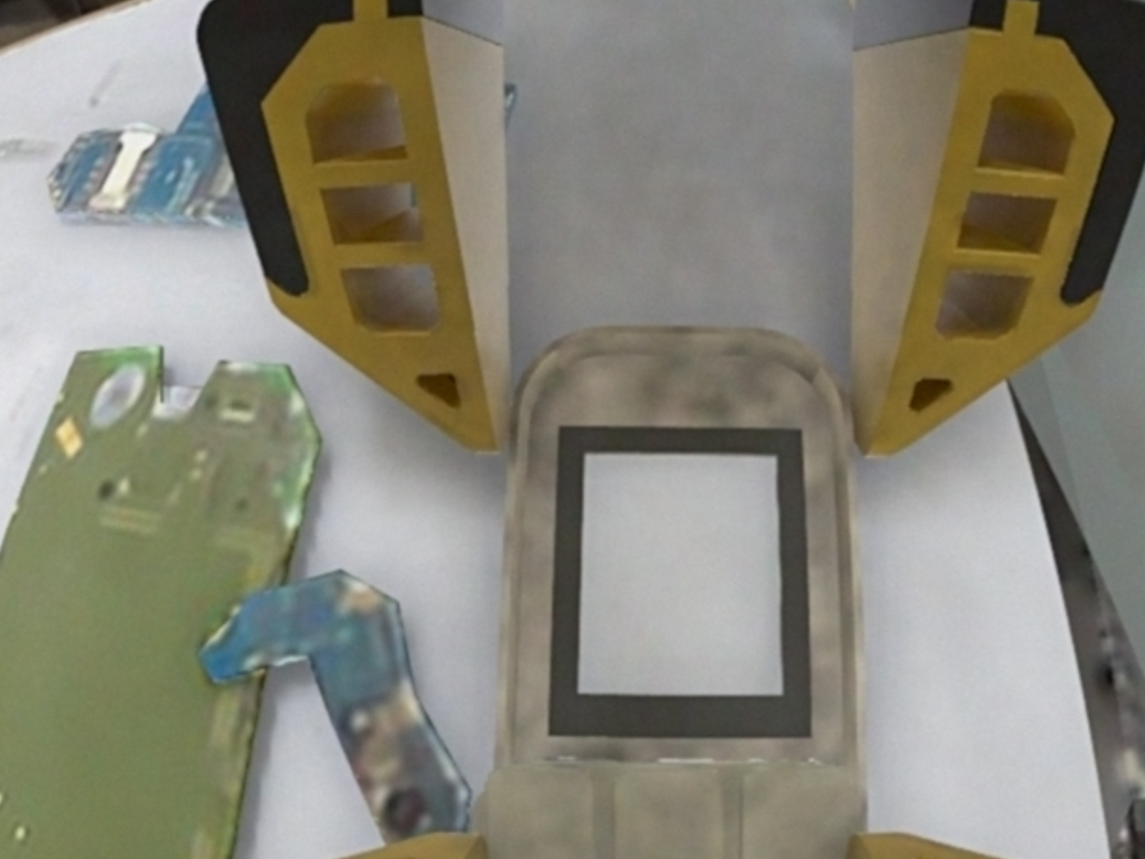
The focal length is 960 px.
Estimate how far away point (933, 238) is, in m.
0.103
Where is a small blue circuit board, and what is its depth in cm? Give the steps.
Position in the image: (370, 664)
Endpoints: (257, 595), (470, 797)
Size in pixels = √((470 - 257)² + (797 - 595)²) = 294 px
Physical size ≈ 4.1 cm
Distance = focal length × physical size / size in pixels = 960 × 4.1 / 294 = 13.4 cm
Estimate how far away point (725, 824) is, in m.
0.091
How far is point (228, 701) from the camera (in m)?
0.128
